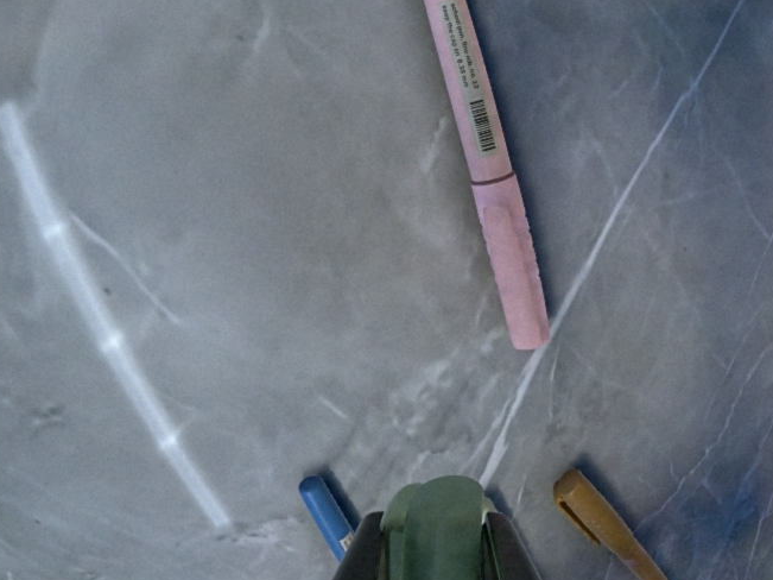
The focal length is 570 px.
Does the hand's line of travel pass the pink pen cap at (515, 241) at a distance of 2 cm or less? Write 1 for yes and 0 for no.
0
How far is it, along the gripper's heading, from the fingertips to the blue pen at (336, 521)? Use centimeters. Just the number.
6.7
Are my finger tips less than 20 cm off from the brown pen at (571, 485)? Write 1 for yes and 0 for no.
1
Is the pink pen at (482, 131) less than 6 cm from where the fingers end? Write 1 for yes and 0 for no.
0
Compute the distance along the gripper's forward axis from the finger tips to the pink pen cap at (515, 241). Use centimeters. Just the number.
8.6
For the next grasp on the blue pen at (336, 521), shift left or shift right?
left
